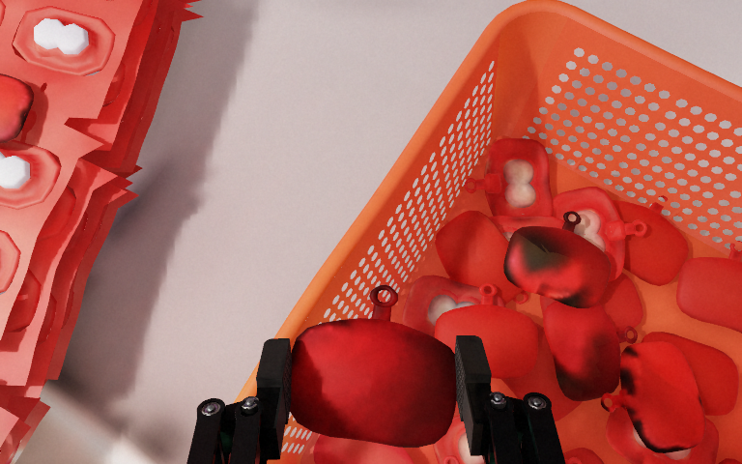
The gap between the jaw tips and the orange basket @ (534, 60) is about 18.6 centimetres.
